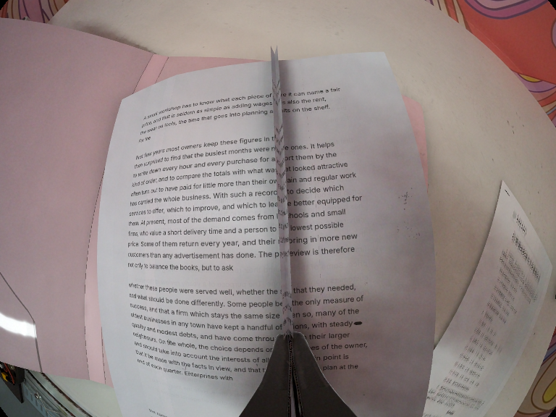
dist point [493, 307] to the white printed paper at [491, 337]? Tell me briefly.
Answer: Straight-line distance, point [493, 307] to the white printed paper at [491, 337]: 3.7cm.
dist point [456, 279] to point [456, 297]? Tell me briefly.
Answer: Straight-line distance, point [456, 279] to point [456, 297]: 1.7cm.
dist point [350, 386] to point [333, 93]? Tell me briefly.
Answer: Straight-line distance, point [350, 386] to point [333, 93]: 14.7cm.
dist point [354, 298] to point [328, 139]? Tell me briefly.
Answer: Straight-line distance, point [354, 298] to point [328, 139]: 7.4cm.
